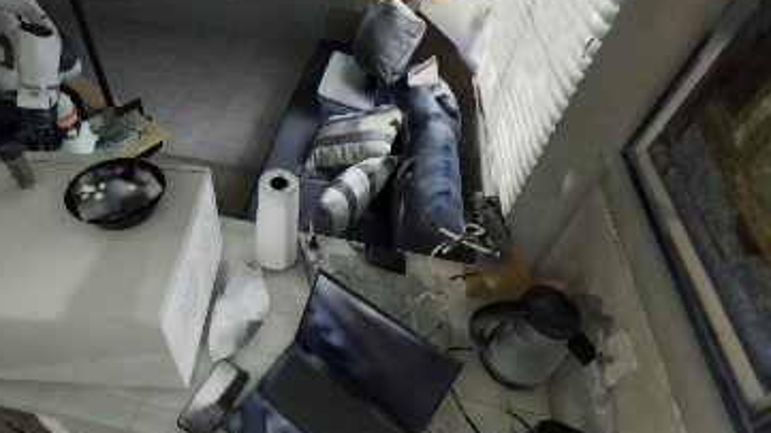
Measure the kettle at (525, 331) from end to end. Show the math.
Physical span ~ 17.2 cm
Edge pixels: (489, 305), (562, 358)
Span in the image = sqrt((562 - 489)**2 + (358 - 305)**2) = 90 px
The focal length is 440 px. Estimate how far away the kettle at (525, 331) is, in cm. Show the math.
Distance = focal length * physical span / span in the image = 440 * 17.2 / 90 = 84.1 cm
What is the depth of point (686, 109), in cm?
68.8
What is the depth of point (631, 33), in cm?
93.1
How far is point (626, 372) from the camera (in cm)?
71.6
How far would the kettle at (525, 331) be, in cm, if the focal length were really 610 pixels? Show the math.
Distance = focal length * physical span / span in the image = 610 * 17.2 / 90 = 116.6 cm
